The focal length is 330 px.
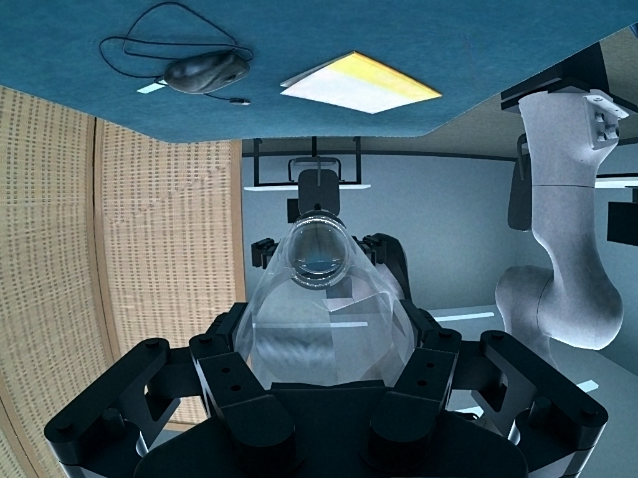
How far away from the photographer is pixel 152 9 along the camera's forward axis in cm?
20.6

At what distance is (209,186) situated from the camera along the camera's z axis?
0.897 meters

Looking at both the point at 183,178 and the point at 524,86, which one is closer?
the point at 524,86

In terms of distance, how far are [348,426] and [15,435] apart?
92.0 centimetres

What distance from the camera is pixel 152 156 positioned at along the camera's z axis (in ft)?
2.879

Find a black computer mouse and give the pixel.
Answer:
(180,74)

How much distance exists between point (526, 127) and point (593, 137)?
0.377 ft

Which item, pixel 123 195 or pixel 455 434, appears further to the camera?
pixel 123 195

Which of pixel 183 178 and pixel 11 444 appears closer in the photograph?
pixel 11 444

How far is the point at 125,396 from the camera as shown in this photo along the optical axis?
7.2 centimetres

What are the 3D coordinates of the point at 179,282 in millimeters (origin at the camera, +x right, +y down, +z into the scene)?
(-419, 131, 922)

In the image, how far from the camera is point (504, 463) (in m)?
0.047

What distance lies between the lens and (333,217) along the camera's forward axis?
0.467 meters

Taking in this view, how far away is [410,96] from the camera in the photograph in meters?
0.481

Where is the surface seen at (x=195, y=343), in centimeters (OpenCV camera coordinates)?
(-4.2, 3.5, 10.2)

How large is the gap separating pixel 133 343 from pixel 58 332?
0.279m

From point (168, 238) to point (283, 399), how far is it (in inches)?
36.95

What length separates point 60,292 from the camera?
0.719 m
